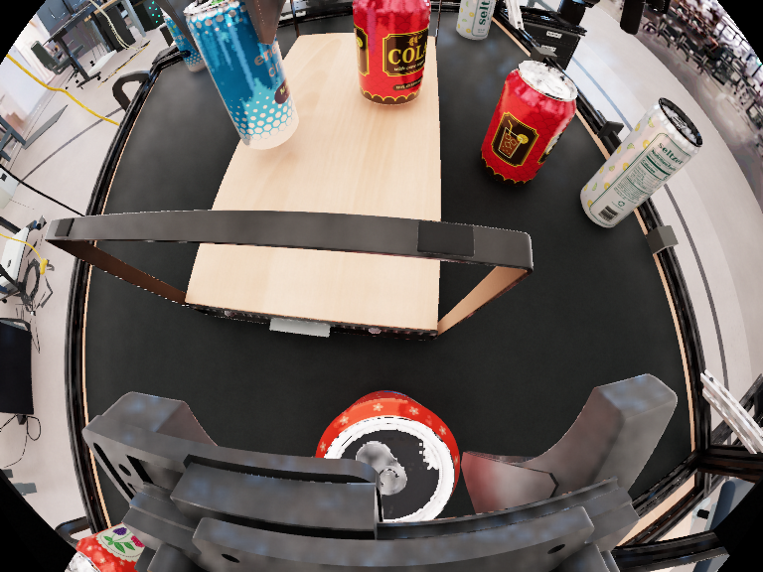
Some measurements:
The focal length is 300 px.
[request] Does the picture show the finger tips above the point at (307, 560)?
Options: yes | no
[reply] yes
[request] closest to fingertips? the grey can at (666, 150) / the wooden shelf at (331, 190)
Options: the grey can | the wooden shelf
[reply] the wooden shelf
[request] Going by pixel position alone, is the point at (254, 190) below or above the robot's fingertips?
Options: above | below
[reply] above
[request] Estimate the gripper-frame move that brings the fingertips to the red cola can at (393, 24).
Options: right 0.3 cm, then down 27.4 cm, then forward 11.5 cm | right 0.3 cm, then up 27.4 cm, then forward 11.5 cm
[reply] right 0.3 cm, then up 27.4 cm, then forward 11.5 cm
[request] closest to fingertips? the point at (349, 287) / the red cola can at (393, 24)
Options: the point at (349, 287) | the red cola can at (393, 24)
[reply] the point at (349, 287)
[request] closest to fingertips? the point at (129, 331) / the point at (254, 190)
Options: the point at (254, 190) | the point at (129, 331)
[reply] the point at (254, 190)
